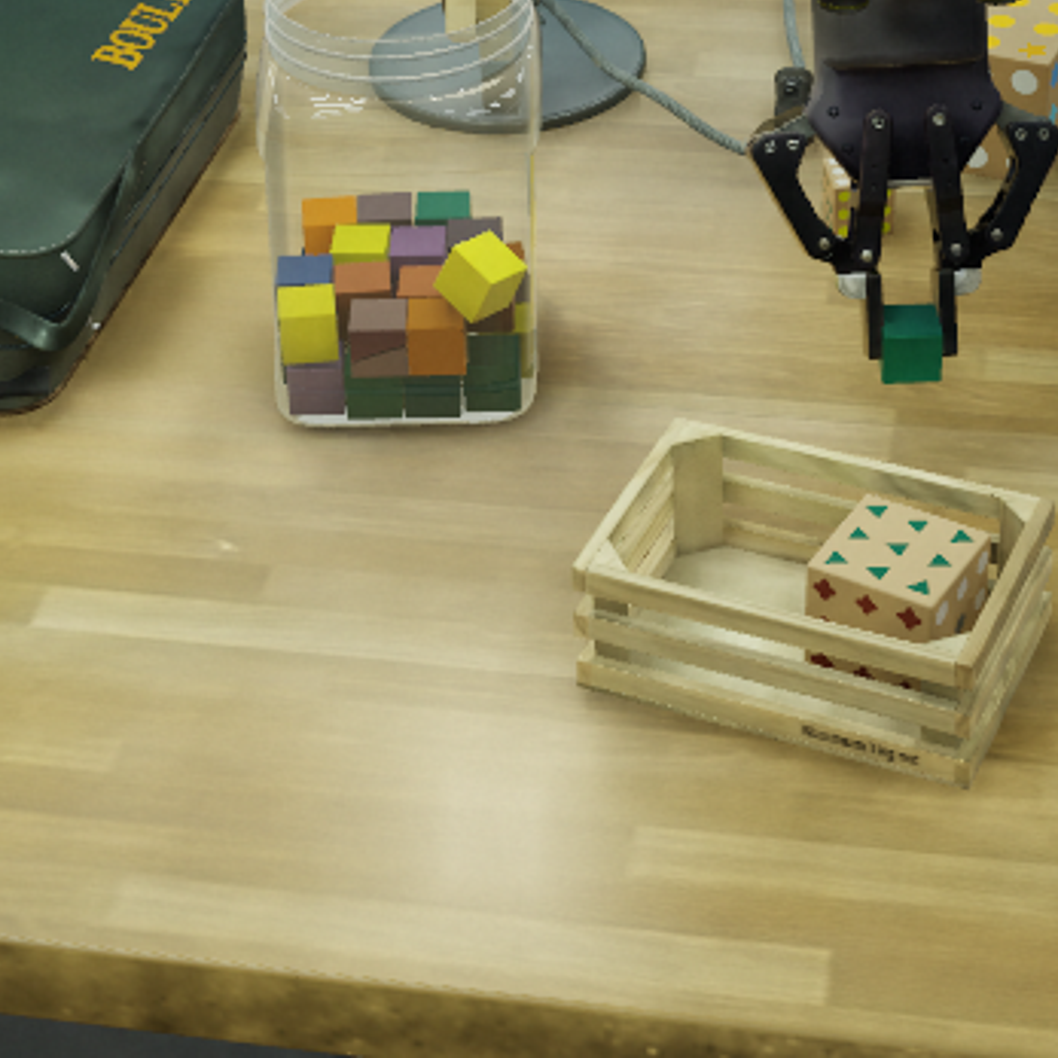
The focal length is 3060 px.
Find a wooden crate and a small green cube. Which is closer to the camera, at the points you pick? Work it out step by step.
Wooden crate: pixel (641, 626), depth ≈ 118.2 cm
Small green cube: pixel (900, 349), depth ≈ 131.7 cm
Compare the depths: 118.2 < 131.7
Closer to the camera: wooden crate
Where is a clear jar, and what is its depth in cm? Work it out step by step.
Pixel: (419, 71)
Edge pixels: (266, 173), (535, 173)
Span in the image = 535 - 266 = 269 px
True span ≈ 11.5 cm
Depth = focal length * true span / span in the image = 3060 * 11.5 / 269 = 130.8 cm
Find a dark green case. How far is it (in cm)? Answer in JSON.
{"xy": [62, 166], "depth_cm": 142.0}
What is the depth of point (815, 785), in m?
1.157
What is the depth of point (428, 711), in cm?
120.5
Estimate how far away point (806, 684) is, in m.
1.156
